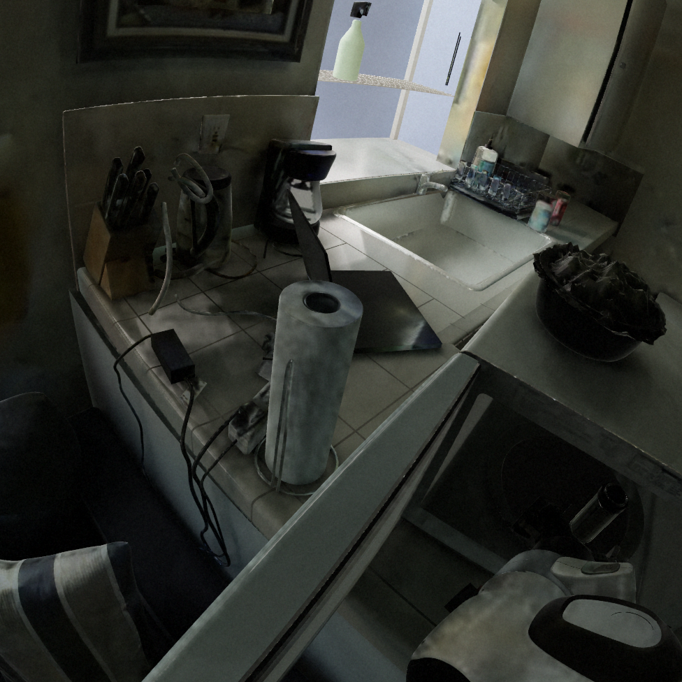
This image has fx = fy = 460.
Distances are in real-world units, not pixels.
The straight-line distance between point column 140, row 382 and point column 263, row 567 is 64.3 centimetres.
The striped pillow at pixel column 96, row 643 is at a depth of 56.4 centimetres.
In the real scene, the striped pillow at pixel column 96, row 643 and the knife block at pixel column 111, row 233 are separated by 70.4 centimetres, point to point.
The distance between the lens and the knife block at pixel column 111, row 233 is 76.0 centimetres.
